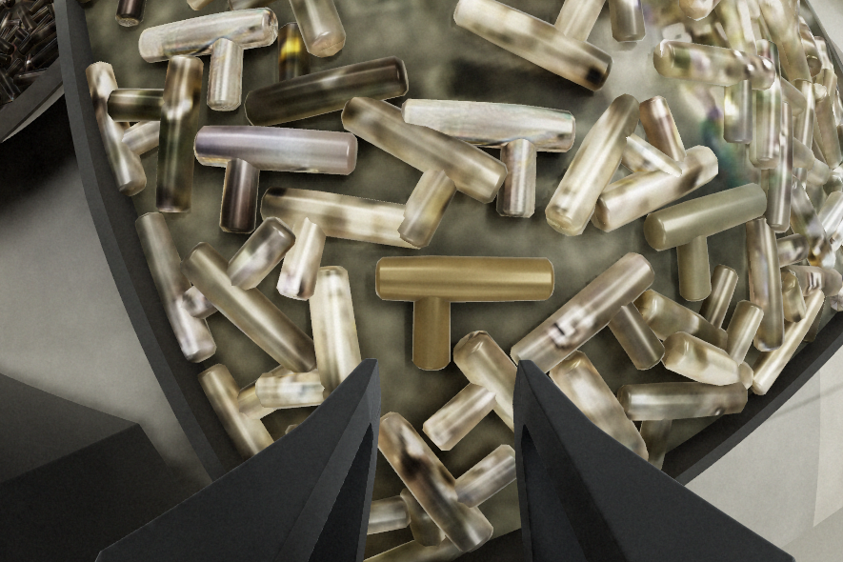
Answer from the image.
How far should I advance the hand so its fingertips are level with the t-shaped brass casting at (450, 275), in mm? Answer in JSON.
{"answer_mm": 26}
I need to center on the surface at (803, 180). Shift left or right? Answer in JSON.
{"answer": "right"}
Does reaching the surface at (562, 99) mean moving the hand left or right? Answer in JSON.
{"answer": "right"}
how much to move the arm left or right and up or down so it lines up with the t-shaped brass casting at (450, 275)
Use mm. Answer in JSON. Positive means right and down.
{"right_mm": 0, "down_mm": -12}
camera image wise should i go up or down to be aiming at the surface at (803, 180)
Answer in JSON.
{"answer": "up"}
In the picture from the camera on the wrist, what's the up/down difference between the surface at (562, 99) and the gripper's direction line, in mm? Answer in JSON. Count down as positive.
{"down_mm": -53}
